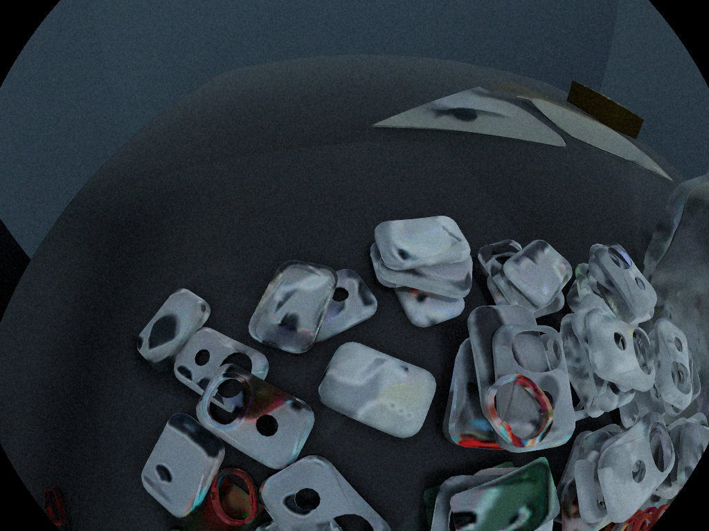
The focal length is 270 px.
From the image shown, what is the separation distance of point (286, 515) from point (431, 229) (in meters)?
0.160

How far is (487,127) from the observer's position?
0.344 meters

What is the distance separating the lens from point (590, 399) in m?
0.088

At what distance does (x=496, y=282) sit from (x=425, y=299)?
1.72 inches

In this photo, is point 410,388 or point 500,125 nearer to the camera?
point 410,388

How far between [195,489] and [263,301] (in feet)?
0.342

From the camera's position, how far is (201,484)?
8.2 centimetres

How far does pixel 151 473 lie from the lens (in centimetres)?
7.8

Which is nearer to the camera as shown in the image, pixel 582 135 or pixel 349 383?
pixel 349 383

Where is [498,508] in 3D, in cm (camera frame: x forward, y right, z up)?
(6.1, 5.2, -8.8)

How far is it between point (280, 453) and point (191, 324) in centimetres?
8.9

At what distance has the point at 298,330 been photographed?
132 mm

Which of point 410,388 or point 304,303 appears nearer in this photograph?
point 410,388

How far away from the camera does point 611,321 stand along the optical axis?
0.084m

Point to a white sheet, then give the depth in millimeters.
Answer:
(584, 126), 473 millimeters

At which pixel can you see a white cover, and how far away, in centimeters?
(286,442), 9.7 centimeters

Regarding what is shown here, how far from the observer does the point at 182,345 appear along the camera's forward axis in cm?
12.9

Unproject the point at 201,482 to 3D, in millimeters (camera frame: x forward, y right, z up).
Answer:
(82, -69, -99)

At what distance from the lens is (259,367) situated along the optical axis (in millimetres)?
122
